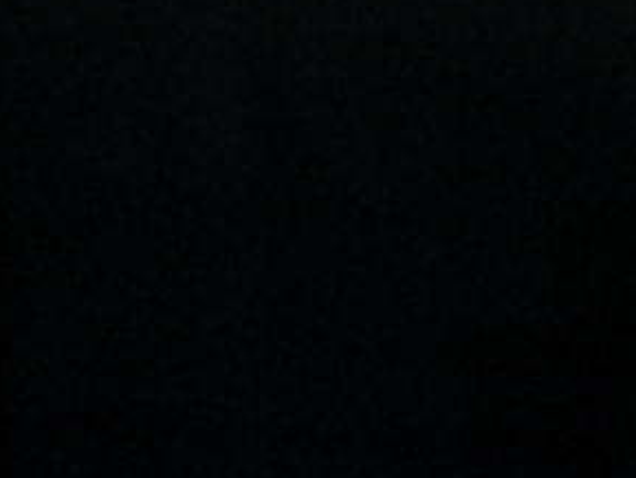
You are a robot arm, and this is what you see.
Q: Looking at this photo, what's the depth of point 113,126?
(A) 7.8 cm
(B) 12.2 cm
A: B
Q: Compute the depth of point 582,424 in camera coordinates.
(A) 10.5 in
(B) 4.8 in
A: B
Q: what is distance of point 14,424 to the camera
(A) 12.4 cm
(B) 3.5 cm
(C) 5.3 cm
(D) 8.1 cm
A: A
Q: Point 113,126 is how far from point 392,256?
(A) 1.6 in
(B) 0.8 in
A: B
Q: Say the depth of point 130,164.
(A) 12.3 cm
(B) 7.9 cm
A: A
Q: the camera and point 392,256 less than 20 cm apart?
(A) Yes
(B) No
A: A
